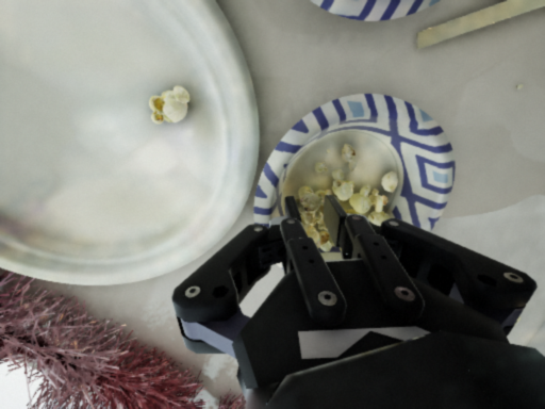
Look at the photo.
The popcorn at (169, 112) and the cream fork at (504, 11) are 22.9cm apart.
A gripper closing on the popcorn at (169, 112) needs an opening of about 2.2cm.
